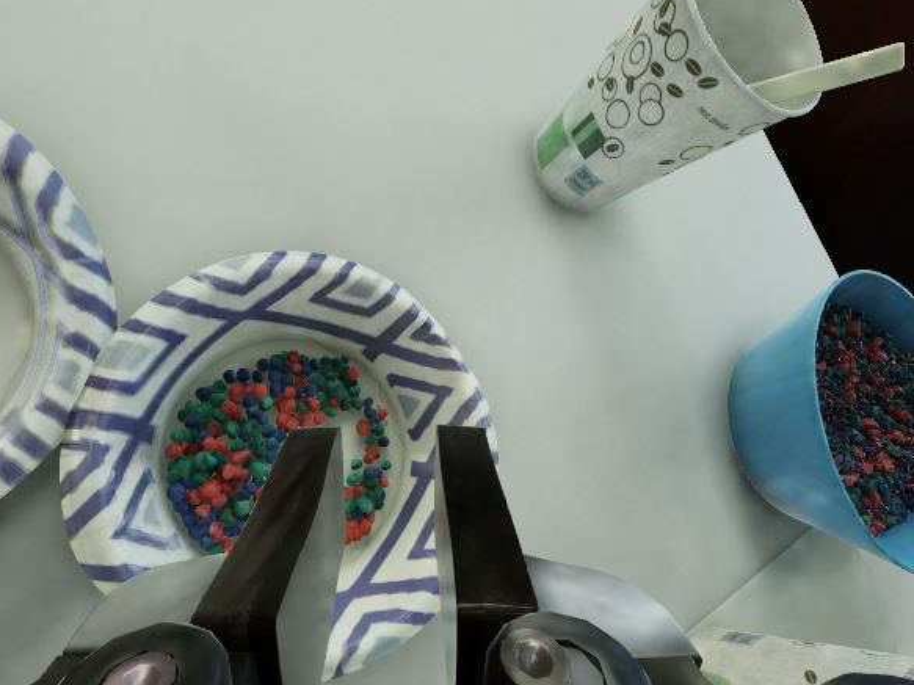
Q: does the tool need to go right to center on the paper cup at (x=695, y=88)
[A] No [B] Yes
A: [B] Yes
Q: fingers to the blue bowl at (x=786, y=417) how far
[A] 61.9 cm [B] 28.6 cm
A: [B] 28.6 cm
Q: Along the approach axis, how far is the spoon ahead of the jaws?
[A] 33.4 cm [B] 18.2 cm [C] 61.5 cm
A: [B] 18.2 cm
Q: What left/right and up/down correction puts the spoon dead ahead of the jaws?
[A] left 17.2 cm; up 8.5 cm [B] right 17.2 cm; down 8.5 cm [C] right 17.2 cm; up 8.5 cm [D] left 17.2 cm; down 8.5 cm
A: [C] right 17.2 cm; up 8.5 cm
